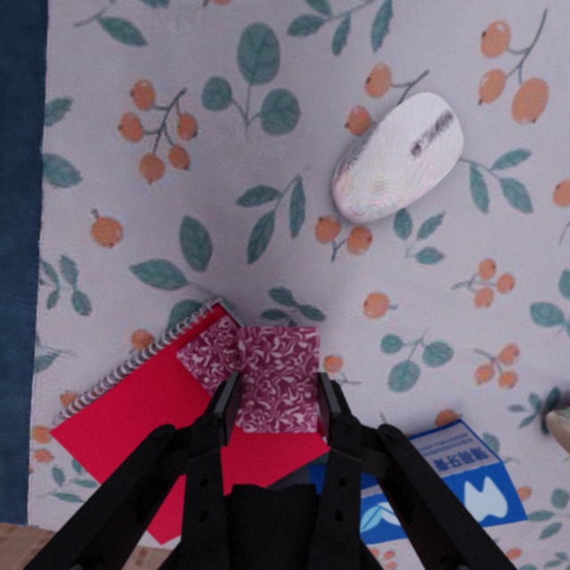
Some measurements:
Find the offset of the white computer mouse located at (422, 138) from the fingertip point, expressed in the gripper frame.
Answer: right 0.092 m, then up 0.169 m, then forward 0.011 m
